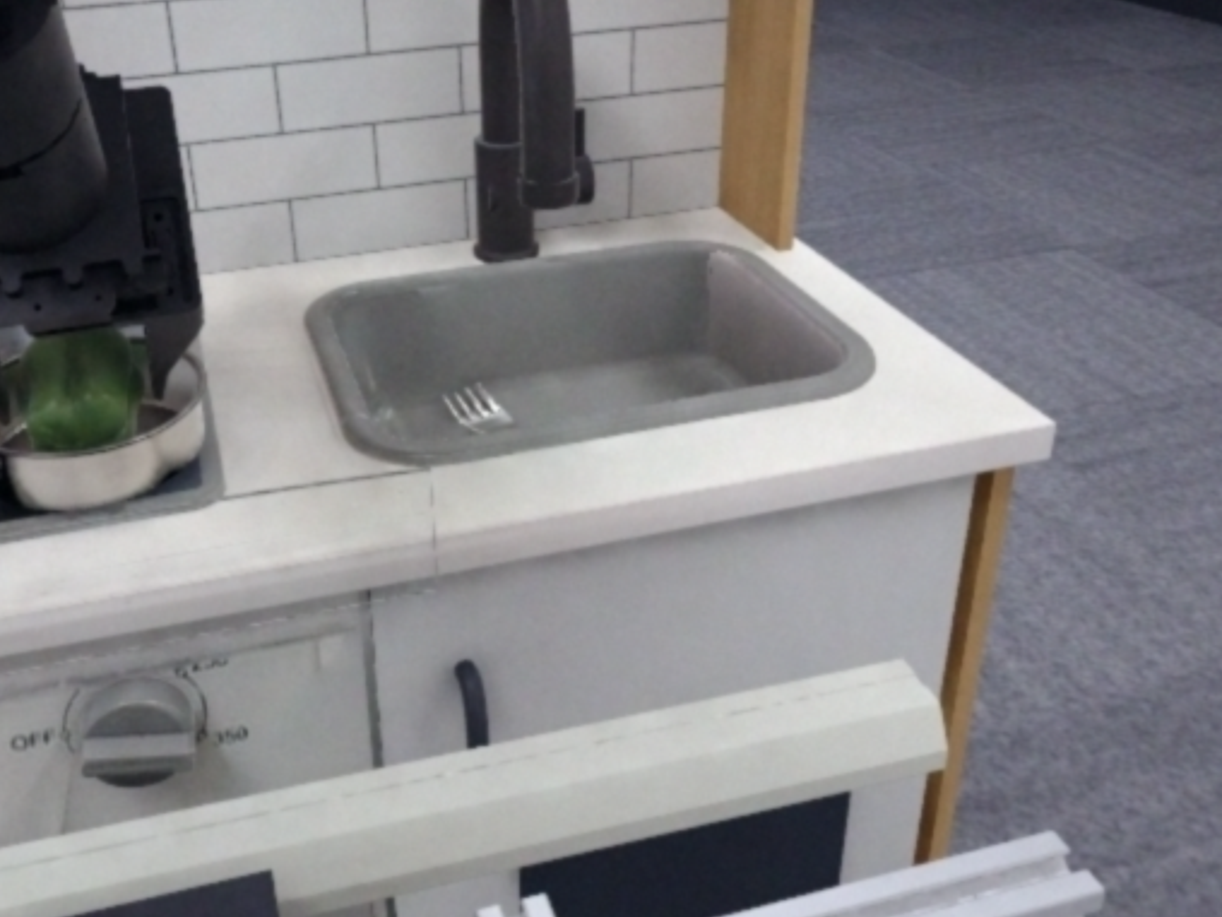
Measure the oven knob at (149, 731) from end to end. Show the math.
Physical size ≈ 4.0 cm
Edge pixels: (79, 731), (194, 731)
Apparent size = 194 - 79 = 115 px
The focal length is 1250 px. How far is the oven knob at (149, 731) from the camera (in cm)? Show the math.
Distance from the camera = focal length × physical size / apparent size = 1250 × 4.0 / 115 = 43.5 cm
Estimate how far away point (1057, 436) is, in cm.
171.0
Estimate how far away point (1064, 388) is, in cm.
183.0
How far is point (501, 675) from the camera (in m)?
0.498
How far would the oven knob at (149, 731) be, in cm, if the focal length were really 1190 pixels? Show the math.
Distance from the camera = focal length × physical size / apparent size = 1190 × 4.0 / 115 = 41.4 cm
